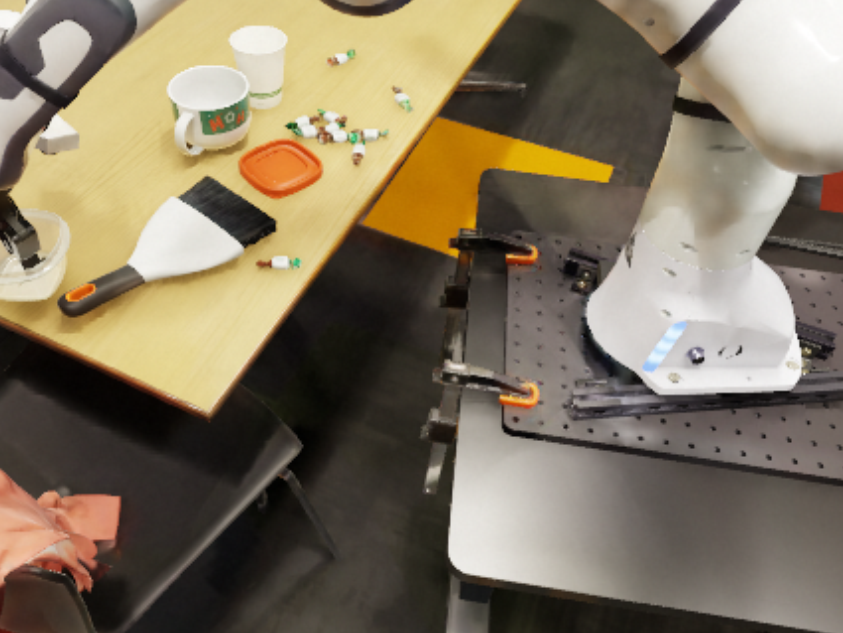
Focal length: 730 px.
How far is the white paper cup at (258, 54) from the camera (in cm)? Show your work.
Real span ~ 13.1 cm
Edge pixels: (258, 25), (258, 108)
Apparent span = 108 - 25 = 83 px
Depth = focal length * real span / apparent span = 730 * 13.1 / 83 = 115.2 cm
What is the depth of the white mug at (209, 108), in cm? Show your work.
Real span ~ 11.4 cm
Edge pixels: (172, 114), (249, 102)
Apparent span = sqrt((249 - 172)**2 + (114 - 102)**2) = 78 px
Depth = focal length * real span / apparent span = 730 * 11.4 / 78 = 106.7 cm
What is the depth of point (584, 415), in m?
0.74
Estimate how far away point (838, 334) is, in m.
0.85
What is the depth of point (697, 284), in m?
0.67
